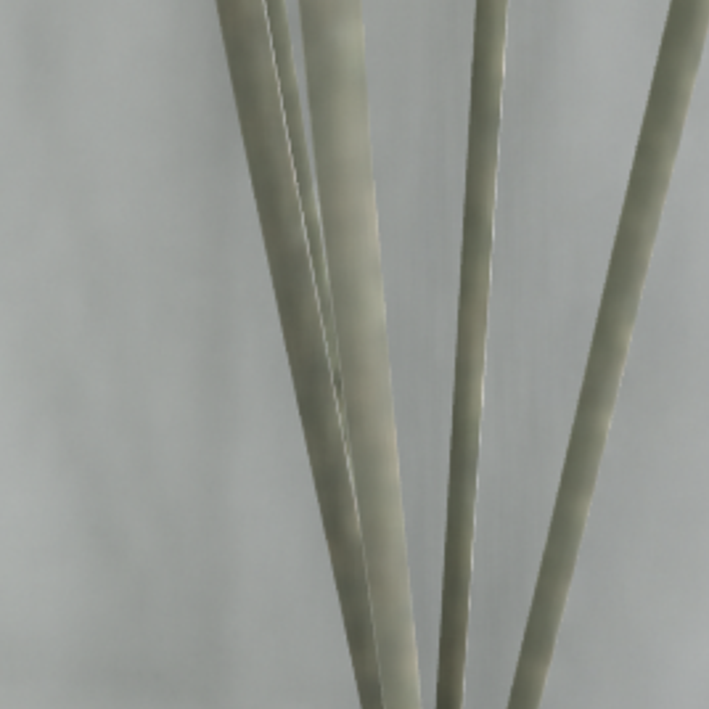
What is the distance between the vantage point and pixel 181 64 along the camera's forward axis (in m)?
0.11

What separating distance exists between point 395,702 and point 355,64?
3.4 centimetres

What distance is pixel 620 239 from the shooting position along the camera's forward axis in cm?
5.4

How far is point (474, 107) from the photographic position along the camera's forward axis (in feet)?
0.23

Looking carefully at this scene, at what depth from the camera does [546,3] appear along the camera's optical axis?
0.11 metres

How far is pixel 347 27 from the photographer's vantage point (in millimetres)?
36

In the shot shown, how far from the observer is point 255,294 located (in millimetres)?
112

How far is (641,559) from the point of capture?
111 millimetres

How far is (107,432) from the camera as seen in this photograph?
0.376 feet

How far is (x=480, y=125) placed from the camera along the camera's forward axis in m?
0.07

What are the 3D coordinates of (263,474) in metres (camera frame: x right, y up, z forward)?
(-0.011, -0.015, 0.114)

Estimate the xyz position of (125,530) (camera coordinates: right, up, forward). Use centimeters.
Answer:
(-2.8, -2.2, 11.6)

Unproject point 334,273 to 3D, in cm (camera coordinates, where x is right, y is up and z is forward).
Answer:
(-0.1, 0.3, 4.0)
